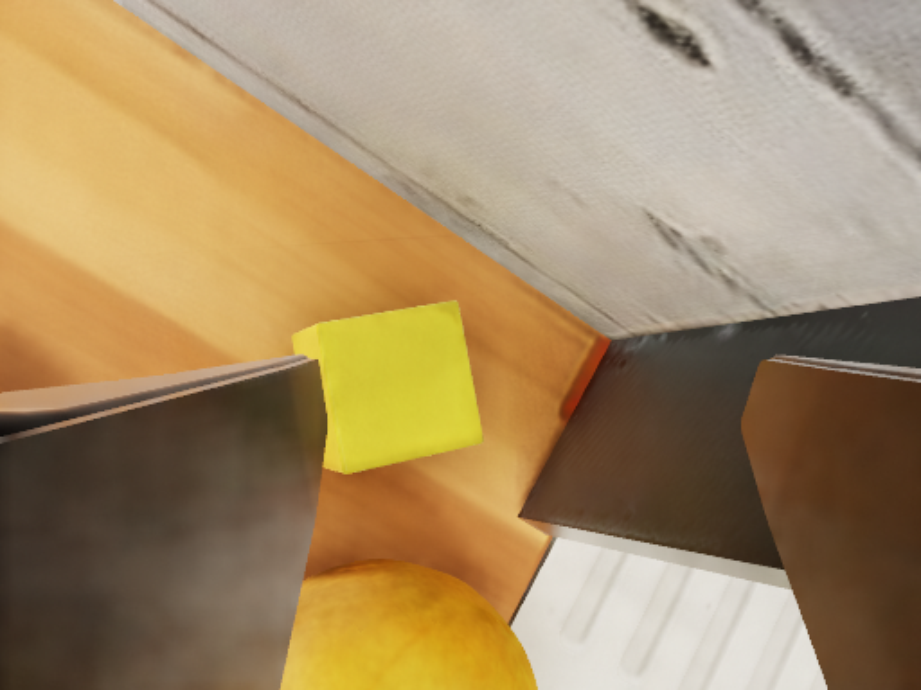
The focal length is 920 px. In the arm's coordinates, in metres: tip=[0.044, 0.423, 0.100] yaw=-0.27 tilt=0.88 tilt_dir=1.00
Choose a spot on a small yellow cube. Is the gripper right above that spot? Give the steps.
Small yellow cube: at (403, 371)
Going straight down, the gripper lands at: (375, 394)
Error right in the image ≈ 0.006 m
Error up in the image ≈ 0.005 m
Image right, in the arm's axes = (cos(yaw), sin(yaw)) = (cos(-0.27), sin(-0.27)) = (0.964, -0.267)
Image up, in the arm's axes = (-sin(yaw), cos(yaw)) = (0.267, 0.964)
Move = error right * image right + error up * image up = 0.006 * (0.964, -0.267) + 0.005 * (0.267, 0.964) = (0.007, 0.003) m
Target = tip + move = (0.044, 0.423) + (0.007, 0.003) = (0.051, 0.426) m
Length of the move = sqrt(0.007^2 + 0.003^2) = 0.008 m
Lined up (within 0.02 m)? 0.008 < 0.02, so yes
